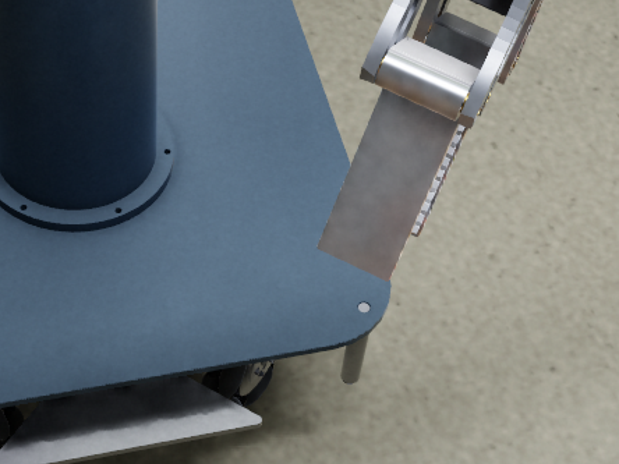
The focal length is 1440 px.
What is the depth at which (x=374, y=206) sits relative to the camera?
41.6 centimetres

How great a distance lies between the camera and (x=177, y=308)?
132.8cm

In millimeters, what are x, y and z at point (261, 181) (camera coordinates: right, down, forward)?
(-47, -50, 1429)

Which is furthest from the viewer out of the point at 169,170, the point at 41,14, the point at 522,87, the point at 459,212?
the point at 522,87

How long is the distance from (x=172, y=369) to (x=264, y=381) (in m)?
0.273

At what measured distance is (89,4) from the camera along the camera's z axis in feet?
3.846

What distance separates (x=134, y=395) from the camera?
140.5 centimetres

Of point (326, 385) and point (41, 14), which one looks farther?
point (326, 385)

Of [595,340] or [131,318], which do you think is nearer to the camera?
[131,318]

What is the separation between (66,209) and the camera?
1371 millimetres

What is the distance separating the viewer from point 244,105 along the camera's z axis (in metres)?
1.490

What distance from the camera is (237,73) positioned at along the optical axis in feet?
4.979

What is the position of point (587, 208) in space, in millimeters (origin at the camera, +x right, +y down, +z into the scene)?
(345, -30, 1777)

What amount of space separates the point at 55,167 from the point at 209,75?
0.249m

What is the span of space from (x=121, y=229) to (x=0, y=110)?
0.533 feet

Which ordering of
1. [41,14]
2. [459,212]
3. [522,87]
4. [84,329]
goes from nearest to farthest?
[41,14]
[84,329]
[459,212]
[522,87]

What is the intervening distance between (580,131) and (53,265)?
0.795 m

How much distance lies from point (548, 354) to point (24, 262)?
0.620 meters

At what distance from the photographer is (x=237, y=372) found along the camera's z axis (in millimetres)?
1435

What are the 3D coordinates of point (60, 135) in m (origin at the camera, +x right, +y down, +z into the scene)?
(-0.220, -0.085, 1.289)

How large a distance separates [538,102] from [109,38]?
817 mm

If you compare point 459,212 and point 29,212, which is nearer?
point 29,212

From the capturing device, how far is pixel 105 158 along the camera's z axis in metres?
1.326
